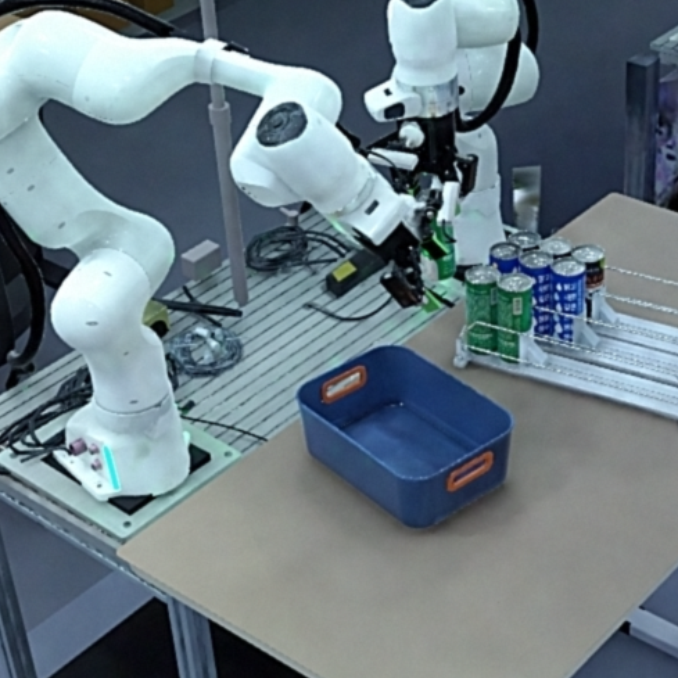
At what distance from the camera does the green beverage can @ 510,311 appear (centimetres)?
The green beverage can @ 510,311 sits about 240 centimetres away.
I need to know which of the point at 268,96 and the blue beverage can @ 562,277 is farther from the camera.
My answer is the blue beverage can @ 562,277.
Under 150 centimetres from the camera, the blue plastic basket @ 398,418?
No.
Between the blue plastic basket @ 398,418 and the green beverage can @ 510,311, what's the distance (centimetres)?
Looks like 23 centimetres.
